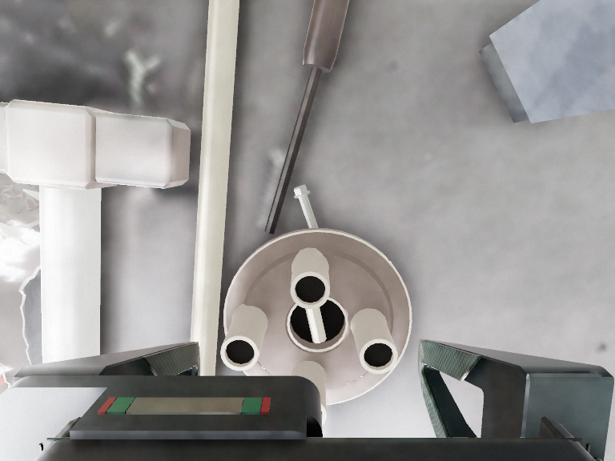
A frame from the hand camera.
Operator: Measured from the camera, is the point at column 96, row 446 farther than the loose bolt at column 306, row 206? (yes/no)
Robot: no
Operator: Checking: how far is the screwdriver at column 318, row 43 from my camera right now, in cm?
Robot: around 17.9 cm
Operator: Quick one: depth of the long cream rod at column 219, row 153, in cm?
Robot: around 18.7 cm
Operator: how far away is the hammer at column 78, row 162 from the camera in this shot
In cm, please.
Robot: around 17.0 cm
Operator: Depth estimate for the point at column 373, row 382, please. In cm, please.
Robot: around 21.4 cm
